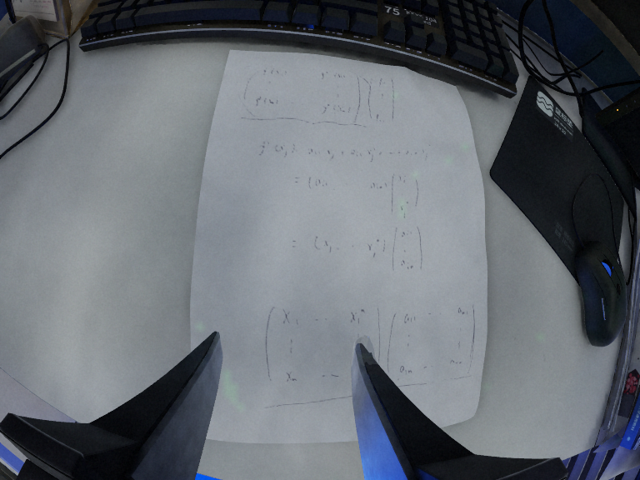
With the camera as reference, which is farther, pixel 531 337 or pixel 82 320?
pixel 531 337

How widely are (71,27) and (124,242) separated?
0.276 metres

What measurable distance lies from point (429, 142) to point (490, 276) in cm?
11.7

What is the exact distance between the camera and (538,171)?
231 millimetres

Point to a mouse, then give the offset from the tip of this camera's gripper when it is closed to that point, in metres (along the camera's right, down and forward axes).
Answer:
(599, 307), offset (0.295, 0.027, 0.087)

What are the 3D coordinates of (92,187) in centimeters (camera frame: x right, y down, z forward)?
(-17.1, -3.9, 16.9)

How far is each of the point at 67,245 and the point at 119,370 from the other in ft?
0.326

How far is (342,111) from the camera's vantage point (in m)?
0.207

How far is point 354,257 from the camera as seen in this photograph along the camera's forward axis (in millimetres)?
188

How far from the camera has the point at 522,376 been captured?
0.195 metres

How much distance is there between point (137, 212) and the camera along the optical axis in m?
0.172

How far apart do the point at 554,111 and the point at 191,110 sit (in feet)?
1.324

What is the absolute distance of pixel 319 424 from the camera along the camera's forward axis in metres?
0.166

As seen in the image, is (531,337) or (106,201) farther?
(531,337)

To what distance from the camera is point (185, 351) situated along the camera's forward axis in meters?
0.163

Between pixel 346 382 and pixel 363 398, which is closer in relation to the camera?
pixel 363 398

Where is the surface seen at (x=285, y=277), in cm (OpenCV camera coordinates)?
(-2.2, 2.3, 18.0)

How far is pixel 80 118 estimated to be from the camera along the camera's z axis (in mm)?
175
